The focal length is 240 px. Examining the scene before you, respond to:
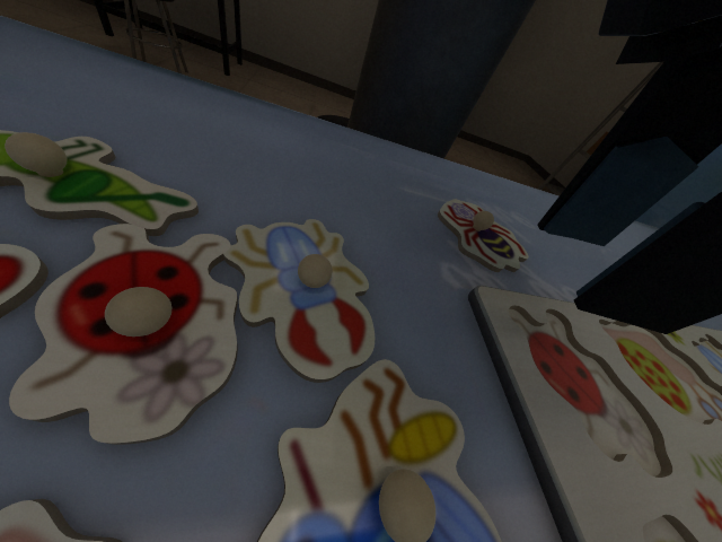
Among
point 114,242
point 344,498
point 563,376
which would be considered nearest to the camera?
point 344,498

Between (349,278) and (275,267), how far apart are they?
28 mm

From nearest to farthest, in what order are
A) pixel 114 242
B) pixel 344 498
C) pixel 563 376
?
pixel 344 498 → pixel 114 242 → pixel 563 376

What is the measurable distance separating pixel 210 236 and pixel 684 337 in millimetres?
266

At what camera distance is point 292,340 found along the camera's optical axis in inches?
2.85

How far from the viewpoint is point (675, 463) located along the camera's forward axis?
84mm

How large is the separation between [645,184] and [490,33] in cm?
23.7

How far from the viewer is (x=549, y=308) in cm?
12.0

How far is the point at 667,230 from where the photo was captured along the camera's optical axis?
0.06m

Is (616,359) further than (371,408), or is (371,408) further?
(616,359)

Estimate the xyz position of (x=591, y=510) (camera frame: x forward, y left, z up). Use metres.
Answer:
(0.065, -0.064, -0.067)

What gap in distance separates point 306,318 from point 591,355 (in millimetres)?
131

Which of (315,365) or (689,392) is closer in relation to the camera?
(315,365)

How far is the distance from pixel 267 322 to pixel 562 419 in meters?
0.10

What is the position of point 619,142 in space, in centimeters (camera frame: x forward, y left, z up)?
(8.7, -9.5, 4.7)

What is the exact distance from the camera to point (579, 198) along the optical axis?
10.0 centimetres

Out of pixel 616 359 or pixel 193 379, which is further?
pixel 616 359

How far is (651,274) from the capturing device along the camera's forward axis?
6.6 cm

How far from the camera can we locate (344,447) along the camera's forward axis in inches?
2.36

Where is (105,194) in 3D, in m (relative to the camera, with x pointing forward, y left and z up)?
(0.084, 0.092, 0.027)

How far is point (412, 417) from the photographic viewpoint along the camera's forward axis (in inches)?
2.74

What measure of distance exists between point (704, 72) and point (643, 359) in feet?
0.41

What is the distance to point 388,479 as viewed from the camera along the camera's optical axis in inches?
2.08
